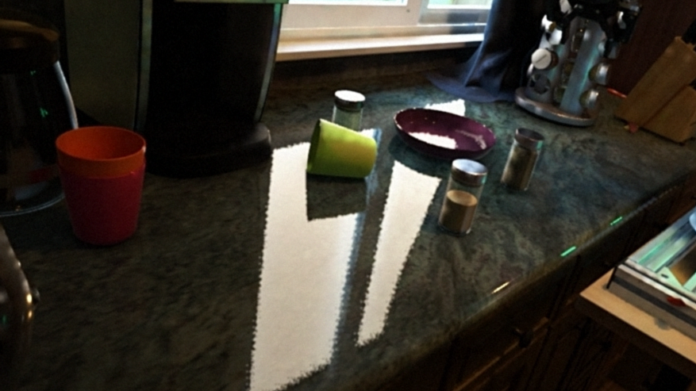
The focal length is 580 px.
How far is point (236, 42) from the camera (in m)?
0.831
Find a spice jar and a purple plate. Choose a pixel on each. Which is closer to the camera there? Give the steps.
Spice jar: pixel (453, 224), depth ≈ 73.3 cm
Purple plate: pixel (440, 128), depth ≈ 108.0 cm
Comparison: 73.3 < 108.0
Closer: spice jar
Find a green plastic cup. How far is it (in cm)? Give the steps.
Position in the image: (339, 157)
Edges: (336, 175), (348, 129)
Apparent size = √((348 − 336)² + (175 − 129)²) = 48 px
Actual size ≈ 6.7 cm
Depth = focal length × actual size ÷ apparent size = 580 × 6.7 ÷ 48 = 81.0 cm
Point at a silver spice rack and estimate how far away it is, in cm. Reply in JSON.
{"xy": [531, 102], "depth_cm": 126.6}
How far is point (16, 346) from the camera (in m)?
0.272
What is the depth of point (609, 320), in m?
0.742
